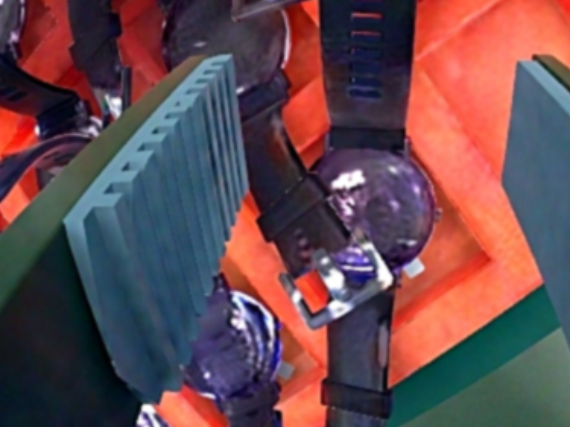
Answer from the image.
Which is nearest the camera out of the black watch at pixel column 371, row 136 and point column 233, row 335?
A. the black watch at pixel column 371, row 136 B. point column 233, row 335
A

Point column 525, row 411 or point column 342, row 394: which one is nearer the camera?
A. point column 525, row 411 B. point column 342, row 394
B

Distance of point column 458, row 175 from the lens?
A. 5.8 inches B. 11.0 inches C. 3.1 inches D. 20.8 inches
A

Order point column 523, row 394 and point column 269, row 225 by distance to the camera: which is closest?
A. point column 269, row 225 B. point column 523, row 394
A

distance from camera to point column 473, row 389?
A. 93.2 inches B. 51.2 inches C. 28.1 inches
C

Please determine how far apart the black watch at pixel column 371, row 136 and point column 458, row 175 are.
A. 0.7 inches B. 0.5 inches C. 0.3 inches D. 1.1 inches
D

Kindly provide the distance between point column 233, row 335 and point column 269, row 225.
A. 2.0 inches B. 0.9 inches C. 0.2 inches D. 0.4 inches
A

